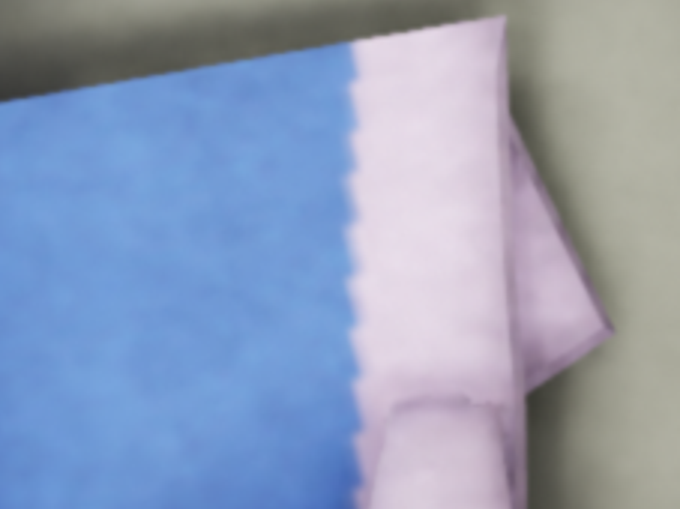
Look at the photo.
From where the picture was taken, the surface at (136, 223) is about 126 mm away.
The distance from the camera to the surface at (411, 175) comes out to 124 mm.
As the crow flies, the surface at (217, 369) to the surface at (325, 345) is 10 mm.
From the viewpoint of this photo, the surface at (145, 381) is 123 mm away.
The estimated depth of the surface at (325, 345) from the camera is 121 mm.
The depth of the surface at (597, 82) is 136 mm.
